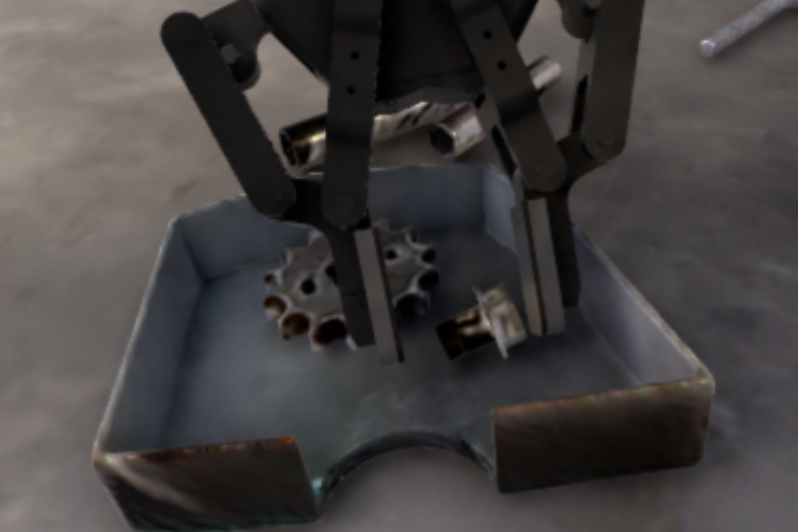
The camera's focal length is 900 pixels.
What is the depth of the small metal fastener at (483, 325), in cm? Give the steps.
Real span ≈ 2.4 cm
Opposite edges: (442, 346), (517, 309)
Apparent span = √((517 − 442)² + (346 − 309)²) = 84 px
Distance from the camera = focal length × real span ÷ apparent span = 900 × 2.4 ÷ 84 = 25.7 cm
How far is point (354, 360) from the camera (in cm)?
27.5
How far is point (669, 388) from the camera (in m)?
0.222
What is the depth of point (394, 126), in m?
0.385
